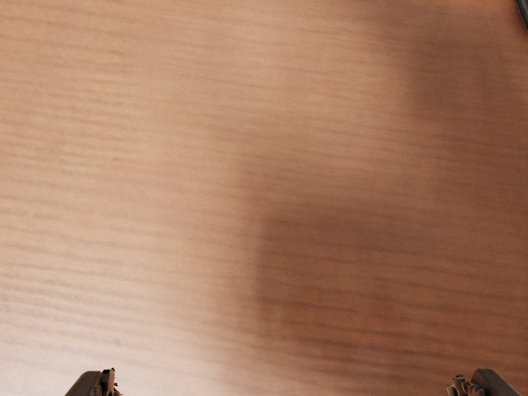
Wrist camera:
Q1. Am I, at my fingertips, closer than 0.049 m to point column 197, row 288? Return a boolean.
A1. False

Q2. Where does point column 107, row 198 sit, left or right, with respect to the gripper? Answer in a sentence.
A2. Aligning the TCP with point column 107, row 198 requires a shift to the left.

Q3. gripper axis vs point column 57, row 362: inside 0.038 m? Return a boolean.
A3. False

